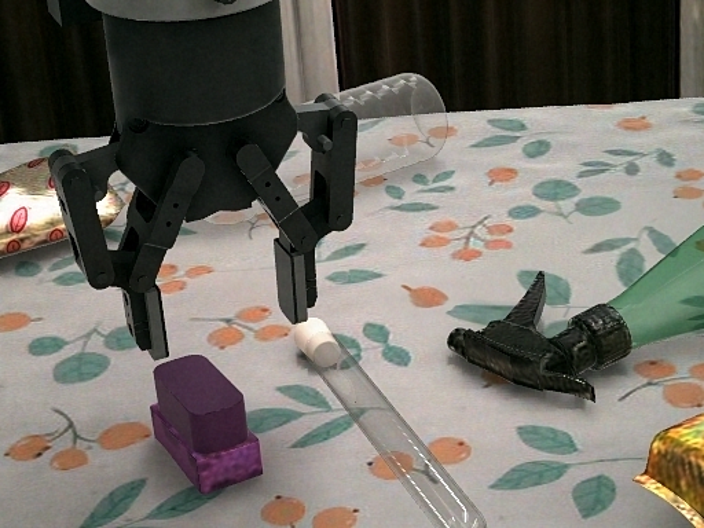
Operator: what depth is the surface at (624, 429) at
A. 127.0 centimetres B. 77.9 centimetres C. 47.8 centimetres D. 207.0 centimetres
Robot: B
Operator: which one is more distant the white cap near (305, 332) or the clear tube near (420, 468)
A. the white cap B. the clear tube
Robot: A
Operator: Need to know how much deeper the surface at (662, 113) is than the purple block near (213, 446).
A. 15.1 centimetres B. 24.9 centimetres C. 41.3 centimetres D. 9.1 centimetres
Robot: C
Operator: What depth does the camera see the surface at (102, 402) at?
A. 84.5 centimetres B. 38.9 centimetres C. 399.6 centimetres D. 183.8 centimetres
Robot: A
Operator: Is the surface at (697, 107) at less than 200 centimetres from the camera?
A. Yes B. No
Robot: A
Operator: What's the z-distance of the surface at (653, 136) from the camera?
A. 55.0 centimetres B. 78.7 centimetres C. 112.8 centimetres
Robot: C
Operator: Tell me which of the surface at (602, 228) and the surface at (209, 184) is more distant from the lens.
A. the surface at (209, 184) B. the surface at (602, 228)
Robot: B
